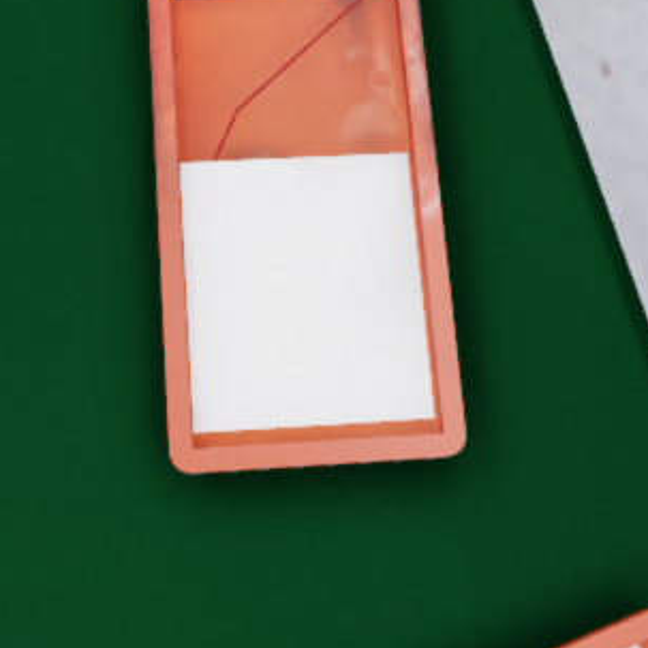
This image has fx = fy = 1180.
Input: Distance between point [63, 135] and point [343, 471] please
Report lengths in millimeters.
Output: 83 millimeters
Input: Where along the depth axis is point [112, 386], counting from the camera? Report lengths in millimeters.
Output: 218 millimeters
Input: How far off is point [112, 386] from point [505, 93]? Report lengths in millimeters.
Output: 97 millimeters
Input: Distance from point [480, 240] to point [332, 364]? Report lengths in millimeters.
Output: 40 millimeters
Input: Say the depth of point [505, 93]. Report lengths in millimeters.
Output: 238 millimeters
Input: depth of point [343, 471]
Report lengths in millimeters.
Output: 221 millimeters
